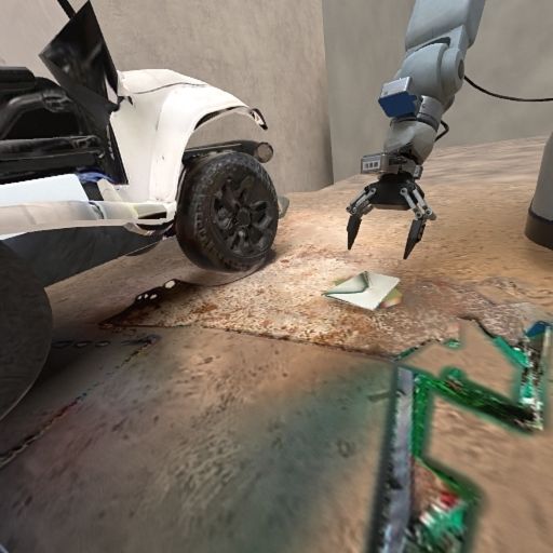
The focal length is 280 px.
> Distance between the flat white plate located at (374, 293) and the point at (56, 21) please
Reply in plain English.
The distance is about 656 millimeters.
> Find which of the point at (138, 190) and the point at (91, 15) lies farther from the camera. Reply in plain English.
The point at (138, 190) is deeper.
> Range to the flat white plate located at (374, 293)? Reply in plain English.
Approximately 487 millimeters.
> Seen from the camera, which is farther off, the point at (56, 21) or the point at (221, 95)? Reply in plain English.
Looks like the point at (221, 95).
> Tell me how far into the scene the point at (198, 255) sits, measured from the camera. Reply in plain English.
Around 603 millimeters.
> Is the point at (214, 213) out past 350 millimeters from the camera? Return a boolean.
true
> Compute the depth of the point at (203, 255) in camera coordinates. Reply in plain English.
Around 596 millimeters.
